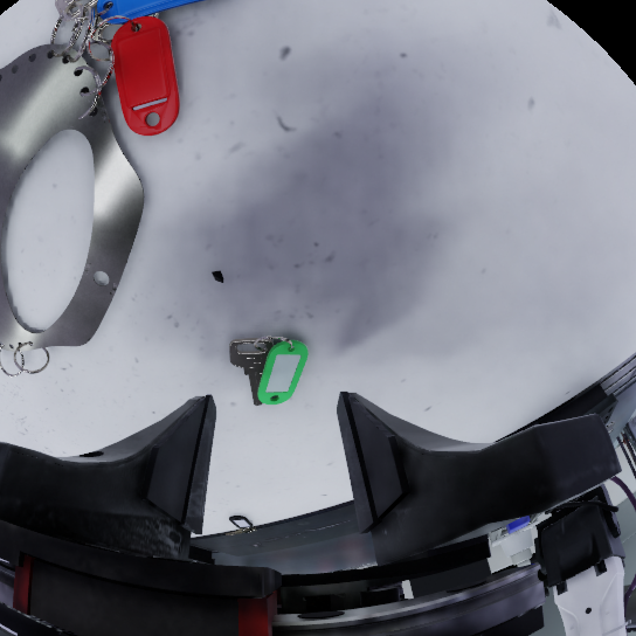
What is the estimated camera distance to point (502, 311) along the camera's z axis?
164mm

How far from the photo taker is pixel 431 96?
0.096 metres

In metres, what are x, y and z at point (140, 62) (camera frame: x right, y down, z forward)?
(-0.055, -0.092, 0.070)

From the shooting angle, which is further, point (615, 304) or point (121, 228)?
point (615, 304)

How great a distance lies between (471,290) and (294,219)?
99 mm

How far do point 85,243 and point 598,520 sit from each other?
399mm

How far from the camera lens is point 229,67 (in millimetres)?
83

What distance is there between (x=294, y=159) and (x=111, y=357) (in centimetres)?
13.8

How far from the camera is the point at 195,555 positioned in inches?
13.85

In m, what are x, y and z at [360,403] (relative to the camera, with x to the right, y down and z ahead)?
(0.018, 0.035, 0.123)

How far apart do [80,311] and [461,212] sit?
7.35 inches

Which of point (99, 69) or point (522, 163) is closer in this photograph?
point (99, 69)

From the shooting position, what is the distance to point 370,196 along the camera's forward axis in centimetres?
12.0

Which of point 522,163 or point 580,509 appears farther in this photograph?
point 580,509

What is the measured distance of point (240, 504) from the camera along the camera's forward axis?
275 mm

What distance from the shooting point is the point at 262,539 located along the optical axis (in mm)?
357

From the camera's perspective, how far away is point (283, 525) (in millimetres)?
321
